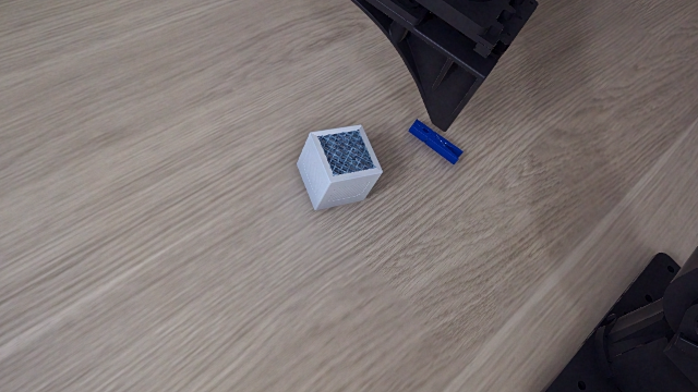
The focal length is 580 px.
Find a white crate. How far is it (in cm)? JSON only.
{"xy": [327, 146], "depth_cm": 37.4}
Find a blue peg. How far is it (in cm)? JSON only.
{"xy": [433, 142], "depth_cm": 44.5}
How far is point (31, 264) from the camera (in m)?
0.320
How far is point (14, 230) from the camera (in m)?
0.327
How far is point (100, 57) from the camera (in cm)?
40.0
